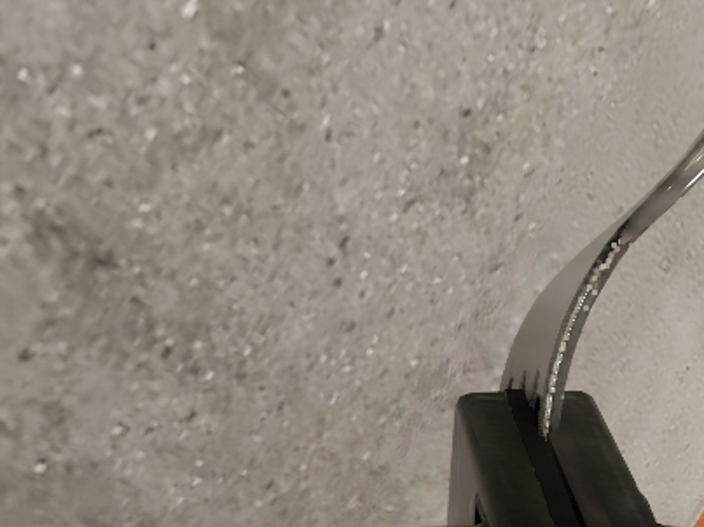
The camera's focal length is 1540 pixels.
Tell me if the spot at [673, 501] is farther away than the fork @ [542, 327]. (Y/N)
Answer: Y
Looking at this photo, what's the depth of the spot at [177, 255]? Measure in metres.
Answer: 0.321m
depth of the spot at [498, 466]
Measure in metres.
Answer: 0.150m
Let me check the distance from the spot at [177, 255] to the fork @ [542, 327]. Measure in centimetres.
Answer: 16.3cm
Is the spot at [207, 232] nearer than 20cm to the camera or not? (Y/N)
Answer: N
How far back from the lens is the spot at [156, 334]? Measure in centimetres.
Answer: 32.9cm
